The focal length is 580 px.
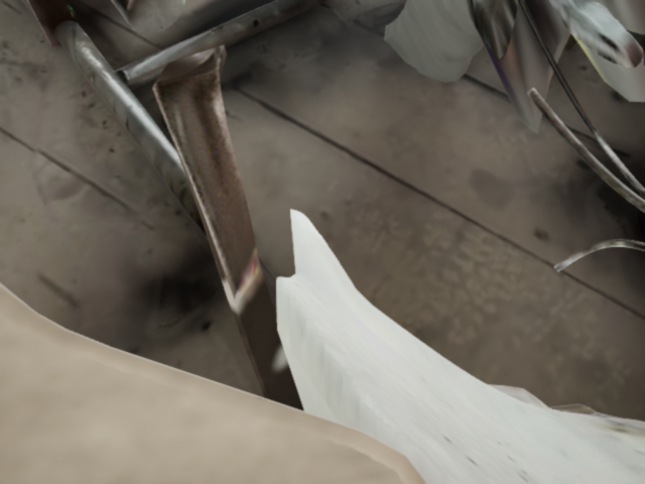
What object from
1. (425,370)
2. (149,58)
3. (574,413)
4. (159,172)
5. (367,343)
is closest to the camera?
(367,343)

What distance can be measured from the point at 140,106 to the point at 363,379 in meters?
0.447

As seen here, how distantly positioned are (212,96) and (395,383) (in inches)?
6.99

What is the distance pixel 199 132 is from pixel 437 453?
0.654ft

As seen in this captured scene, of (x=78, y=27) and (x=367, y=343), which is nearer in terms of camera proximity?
(x=367, y=343)

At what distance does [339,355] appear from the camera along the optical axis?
24.4 centimetres

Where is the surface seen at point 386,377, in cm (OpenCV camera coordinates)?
(2.9, 6.1, 26.2)

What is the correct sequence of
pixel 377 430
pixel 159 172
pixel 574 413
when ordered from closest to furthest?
pixel 377 430 < pixel 574 413 < pixel 159 172

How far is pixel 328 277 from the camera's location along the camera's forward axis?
28.7 cm

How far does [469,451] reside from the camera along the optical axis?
0.881 feet

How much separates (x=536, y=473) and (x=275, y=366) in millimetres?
170

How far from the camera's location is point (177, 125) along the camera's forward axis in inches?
12.21

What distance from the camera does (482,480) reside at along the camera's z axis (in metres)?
0.257

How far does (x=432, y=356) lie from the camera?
331mm

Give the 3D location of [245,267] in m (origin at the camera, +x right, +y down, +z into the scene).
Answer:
(-0.043, 0.014, 0.322)

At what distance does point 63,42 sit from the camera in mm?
624

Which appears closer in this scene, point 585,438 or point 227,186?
point 227,186

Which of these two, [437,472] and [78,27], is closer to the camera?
[437,472]

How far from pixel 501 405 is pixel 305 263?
0.155m

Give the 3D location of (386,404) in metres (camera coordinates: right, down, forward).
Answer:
(0.027, 0.068, 0.243)

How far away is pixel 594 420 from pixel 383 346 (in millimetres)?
210

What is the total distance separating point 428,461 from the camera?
235 mm

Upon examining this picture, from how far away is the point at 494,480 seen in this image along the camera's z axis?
265 millimetres
